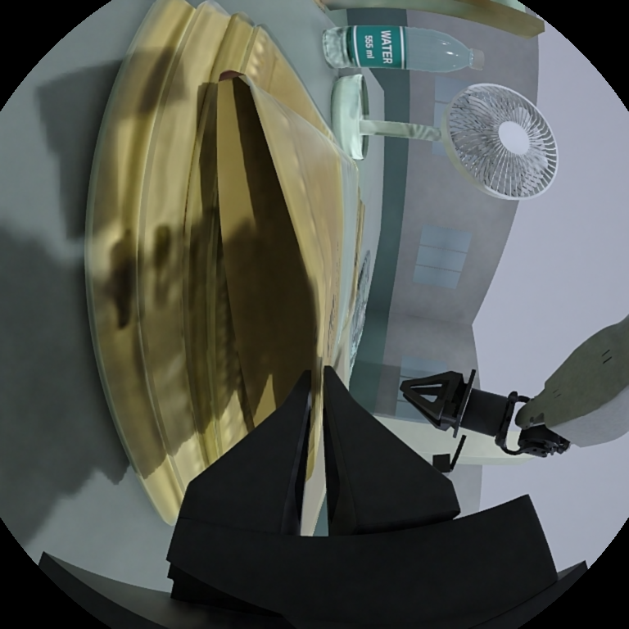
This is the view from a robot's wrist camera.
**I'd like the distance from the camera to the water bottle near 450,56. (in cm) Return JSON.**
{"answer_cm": 15.5}

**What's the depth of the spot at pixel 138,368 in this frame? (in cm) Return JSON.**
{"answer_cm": 7.6}

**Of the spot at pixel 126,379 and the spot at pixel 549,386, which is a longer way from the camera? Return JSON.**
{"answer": "spot at pixel 549,386"}

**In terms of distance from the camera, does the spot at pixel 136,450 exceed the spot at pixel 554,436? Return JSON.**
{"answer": false}

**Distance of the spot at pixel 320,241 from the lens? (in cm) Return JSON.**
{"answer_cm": 9.3}

